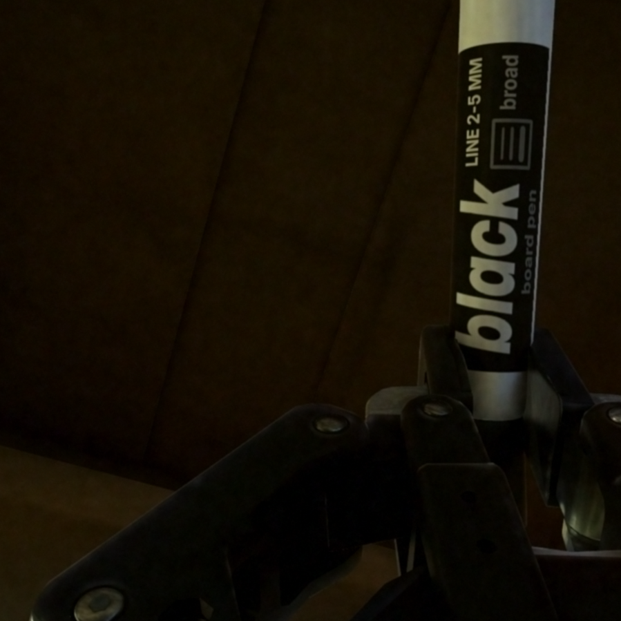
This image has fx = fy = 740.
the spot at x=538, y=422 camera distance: 5.5 in
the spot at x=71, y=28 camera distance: 15.4 in
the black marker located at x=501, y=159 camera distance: 5.7 in
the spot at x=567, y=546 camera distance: 5.0 in
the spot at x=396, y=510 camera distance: 4.6 in
